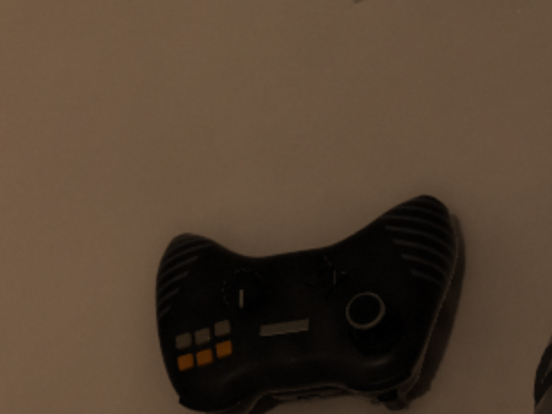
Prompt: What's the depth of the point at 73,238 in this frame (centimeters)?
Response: 76.5 cm

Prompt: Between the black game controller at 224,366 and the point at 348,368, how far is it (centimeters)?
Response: 6.0 cm

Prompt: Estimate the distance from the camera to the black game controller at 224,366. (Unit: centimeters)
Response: 64.3 cm

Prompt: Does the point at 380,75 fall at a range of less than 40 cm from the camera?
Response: no

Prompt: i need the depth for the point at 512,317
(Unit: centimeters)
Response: 65.2 cm

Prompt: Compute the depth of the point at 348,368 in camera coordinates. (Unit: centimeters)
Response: 62.4 cm

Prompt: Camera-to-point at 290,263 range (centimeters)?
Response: 65.9 cm

